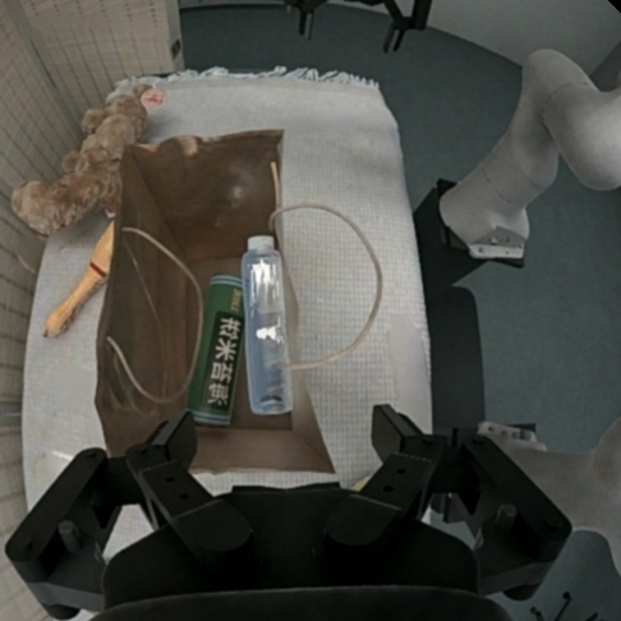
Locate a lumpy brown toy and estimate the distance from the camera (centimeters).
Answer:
(53, 211), 35.2 centimeters

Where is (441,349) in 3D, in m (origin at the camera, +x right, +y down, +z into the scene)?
(0.500, 0.141, 1.130)

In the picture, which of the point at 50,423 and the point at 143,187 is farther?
the point at 50,423

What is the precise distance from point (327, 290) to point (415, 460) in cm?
43.8

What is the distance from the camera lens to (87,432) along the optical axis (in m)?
0.39

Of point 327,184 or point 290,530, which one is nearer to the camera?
point 290,530

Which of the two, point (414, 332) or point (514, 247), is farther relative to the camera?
point (514, 247)

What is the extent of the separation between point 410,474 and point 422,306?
48.9cm

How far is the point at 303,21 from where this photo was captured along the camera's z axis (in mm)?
242

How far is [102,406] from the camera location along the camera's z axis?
0.17 meters

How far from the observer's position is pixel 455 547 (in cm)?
5.0

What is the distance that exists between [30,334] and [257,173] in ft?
1.63

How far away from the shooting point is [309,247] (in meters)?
0.53

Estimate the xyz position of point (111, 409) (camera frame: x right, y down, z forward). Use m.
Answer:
(-0.141, 0.068, 0.186)

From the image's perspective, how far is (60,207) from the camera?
1.187 ft

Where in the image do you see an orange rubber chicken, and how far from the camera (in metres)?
(100, 263), 0.429 metres

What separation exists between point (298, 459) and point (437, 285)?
0.69 metres

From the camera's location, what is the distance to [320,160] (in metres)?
0.59

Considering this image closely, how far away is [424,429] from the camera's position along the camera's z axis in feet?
1.54
